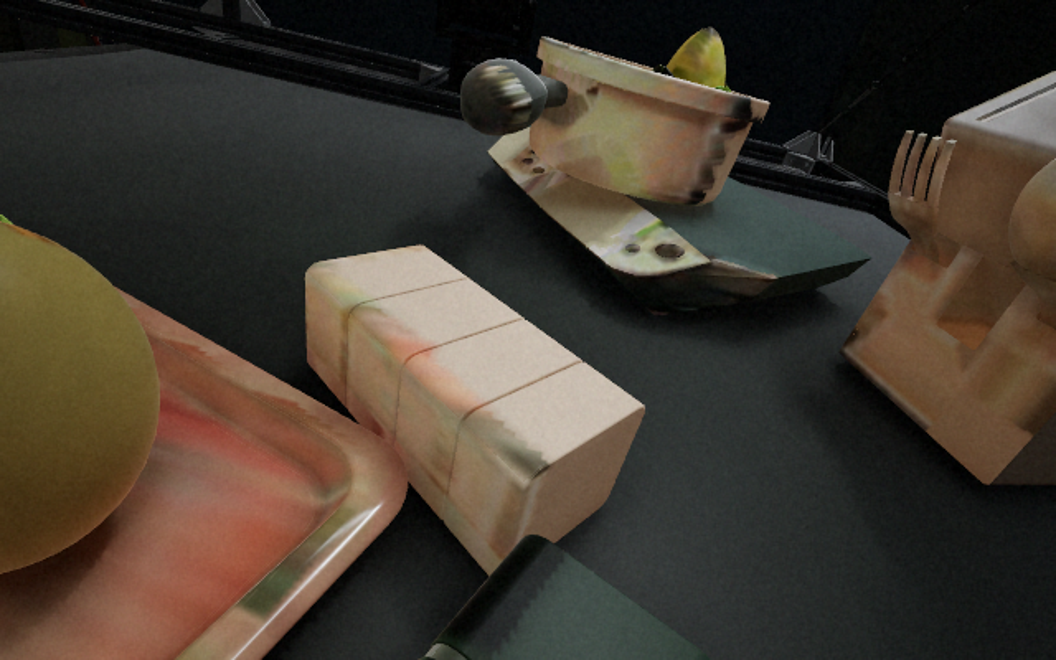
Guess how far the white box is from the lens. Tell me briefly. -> The white box has a depth from the camera of 12.3 centimeters.
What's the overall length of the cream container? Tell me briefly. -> The object referred to as the cream container is roughly 13.8 centimeters long.
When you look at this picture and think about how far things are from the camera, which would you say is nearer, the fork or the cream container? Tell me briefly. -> Between the fork and the cream container, the lens is nearest to the fork.
